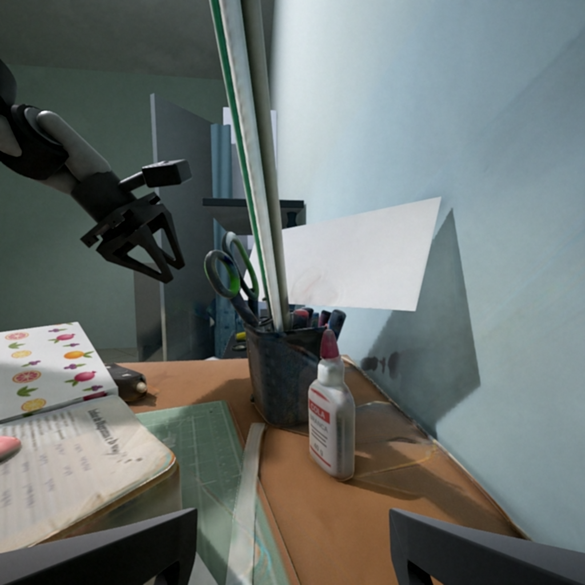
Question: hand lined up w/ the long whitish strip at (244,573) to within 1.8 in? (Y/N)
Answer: N

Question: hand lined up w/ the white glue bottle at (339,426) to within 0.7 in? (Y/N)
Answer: N

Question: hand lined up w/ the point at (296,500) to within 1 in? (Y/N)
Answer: N

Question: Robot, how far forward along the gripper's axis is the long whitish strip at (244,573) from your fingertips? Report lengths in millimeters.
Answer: roughly 73 mm

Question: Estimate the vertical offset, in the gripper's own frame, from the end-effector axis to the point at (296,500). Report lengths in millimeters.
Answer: down 53 mm

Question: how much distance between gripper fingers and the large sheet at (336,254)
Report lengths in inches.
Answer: roughly 10.5 in

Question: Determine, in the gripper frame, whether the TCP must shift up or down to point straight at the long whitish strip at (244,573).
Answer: down

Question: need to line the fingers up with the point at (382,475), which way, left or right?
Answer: right

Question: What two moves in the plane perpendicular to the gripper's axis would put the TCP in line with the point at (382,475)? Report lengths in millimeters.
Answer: right 70 mm, down 47 mm

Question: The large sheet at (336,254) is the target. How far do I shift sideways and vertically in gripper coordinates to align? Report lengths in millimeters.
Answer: right 47 mm, up 148 mm

